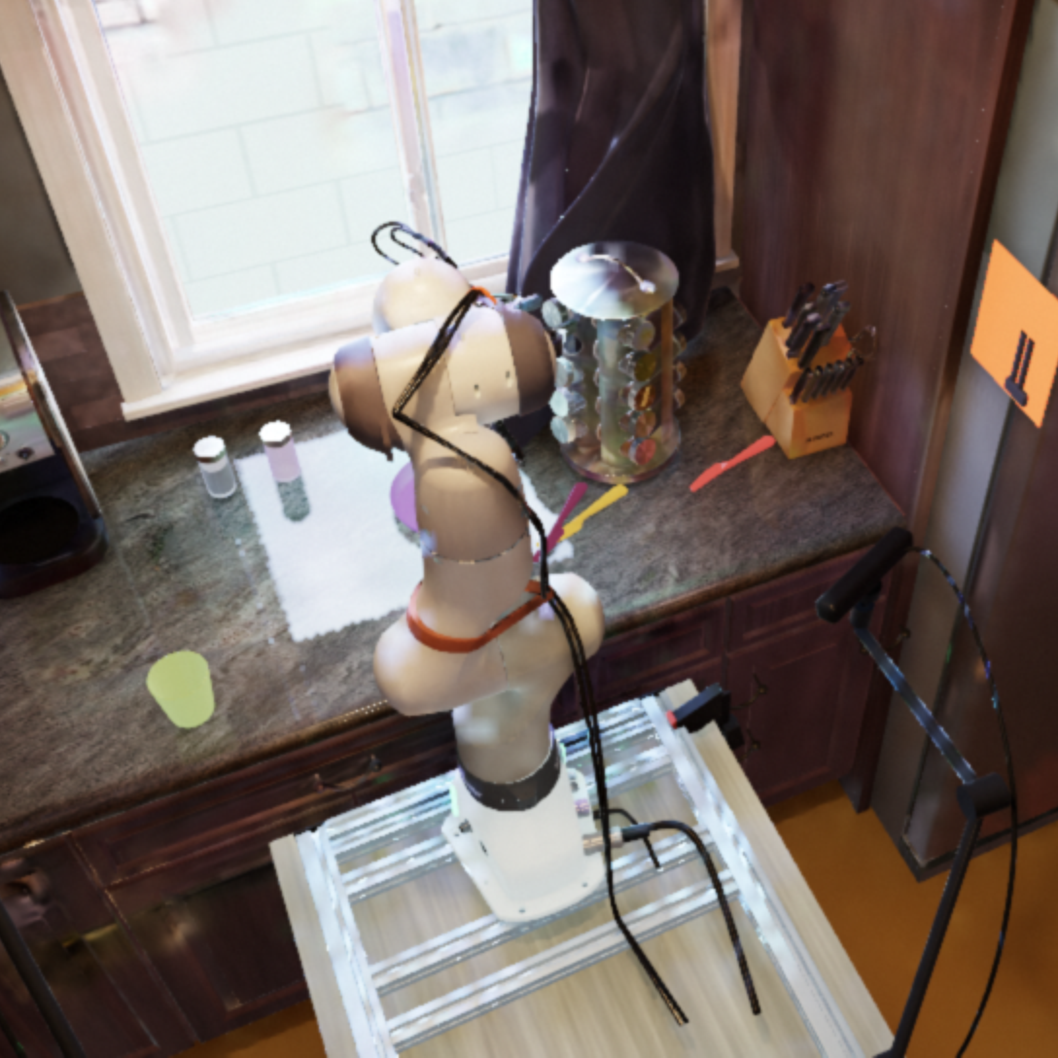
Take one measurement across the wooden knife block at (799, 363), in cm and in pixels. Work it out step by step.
Actual size ~ 16.1 cm
Edge pixels: (756, 348), (849, 381)
Size in pixels = sqrt((849 - 756)**2 + (381 - 348)**2) = 99 px
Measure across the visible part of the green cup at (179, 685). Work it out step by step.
Actual size ~ 9.6 cm
Edge pixels: (174, 653), (186, 727)
Size in pixels = sqrt((186 - 174)**2 + (727 - 653)**2) = 75 px
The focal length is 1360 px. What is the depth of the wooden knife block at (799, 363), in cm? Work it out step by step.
Distance = focal length * actual size / size in pixels = 1360 * 16.1 / 99 = 221.2 cm
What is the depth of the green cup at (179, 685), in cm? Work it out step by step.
Distance = focal length * actual size / size in pixels = 1360 * 9.6 / 75 = 174.1 cm
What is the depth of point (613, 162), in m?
2.033
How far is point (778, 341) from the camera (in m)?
2.053
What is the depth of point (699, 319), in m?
2.339
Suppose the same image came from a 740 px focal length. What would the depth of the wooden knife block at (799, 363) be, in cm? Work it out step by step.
Distance = focal length * actual size / size in pixels = 740 * 16.1 / 99 = 120.3 cm
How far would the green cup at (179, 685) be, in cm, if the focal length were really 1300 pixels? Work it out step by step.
Distance = focal length * actual size / size in pixels = 1300 * 9.6 / 75 = 166.4 cm
